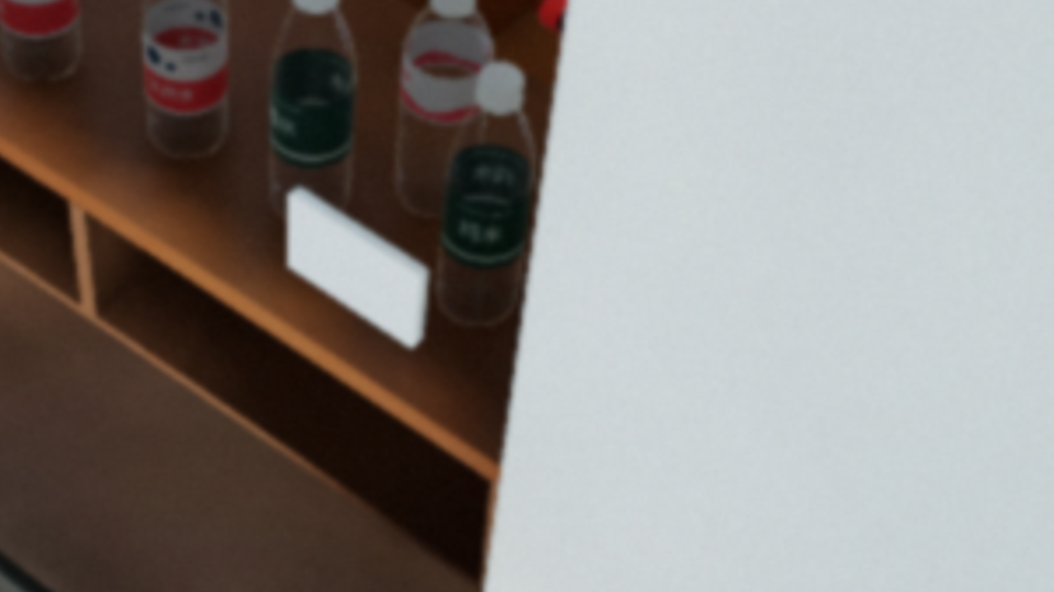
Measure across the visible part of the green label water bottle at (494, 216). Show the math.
True span ≈ 6.2 cm
Opposite edges: (441, 211), (528, 220)
Span in pixels = √((528 − 441)² + (220 − 211)²) = 87 px
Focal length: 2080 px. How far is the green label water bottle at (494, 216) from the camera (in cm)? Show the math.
Distance = focal length × true span ÷ span in pixels = 2080 × 6.2 ÷ 87 = 148.2 cm
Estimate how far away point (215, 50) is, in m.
1.567
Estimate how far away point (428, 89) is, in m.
1.517
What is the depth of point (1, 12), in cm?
164.0
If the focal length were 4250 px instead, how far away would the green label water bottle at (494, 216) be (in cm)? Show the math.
Distance = focal length × true span ÷ span in pixels = 4250 × 6.2 ÷ 87 = 302.9 cm
